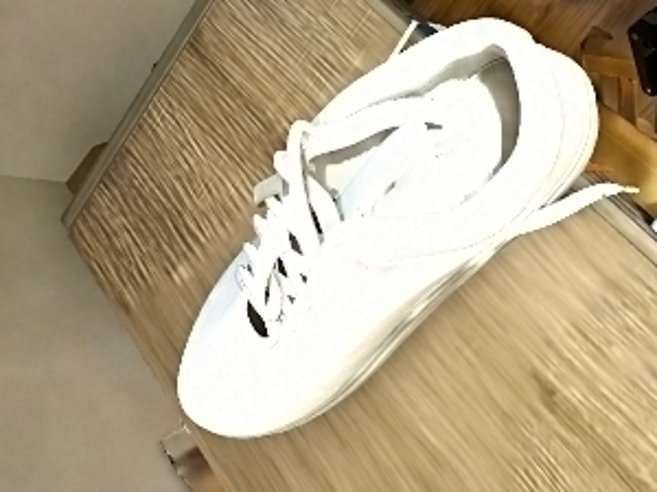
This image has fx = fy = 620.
Question: What's the range from the camera to the white shoe at column 460, row 165? Report lengths in cm. A rough figure will do. Write numbers in words.
Answer: Thirty-one centimetres.

Question: Estimate how far from the lens the point at column 169, row 18 is. Report lengths in cm. A rough figure will do. Write numbers in words.
Answer: One hundred forty-two centimetres.

Question: Tell which is farther away: the point at column 125, row 287 or the point at column 158, row 12.
Answer: The point at column 158, row 12.

Question: Checking: how far is the point at column 373, row 64 from my camera right now? Report lengths in cm. A rough figure will do. Write numbers in words.
Answer: Thirty-seven centimetres.

Question: Is the point at column 268, row 469 located more distant from the camera compared to the point at column 566, row 401? Reply YES or NO.
Answer: YES.

Question: what is distance of the point at column 202, row 20 to the camera
Report lengths in cm. A rough figure will do. Write numbers in words.
Answer: Forty-five centimetres.

Question: Report the point-to-point distance between the point at column 566, row 401 and the white shoe at column 460, row 165. Report lengths in cm. A rough figure will do. Write numbers in words.
Answer: Thirteen centimetres.

Question: Straight-line distance, the point at column 268, row 469 to the point at column 169, row 18? Report lengths in cm. A rough figure will do. Write numbers in words.
Answer: One hundred twenty-five centimetres.

